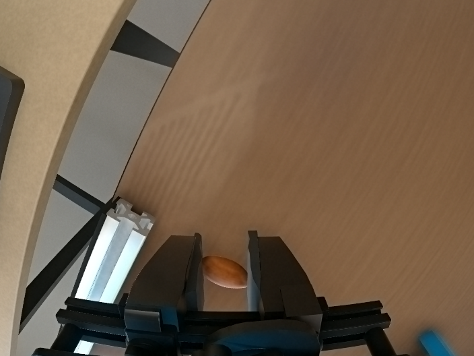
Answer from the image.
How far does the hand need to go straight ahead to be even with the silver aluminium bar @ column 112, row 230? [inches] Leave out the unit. 0.3
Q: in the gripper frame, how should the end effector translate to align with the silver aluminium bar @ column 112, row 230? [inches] left 1.9, up 0.3
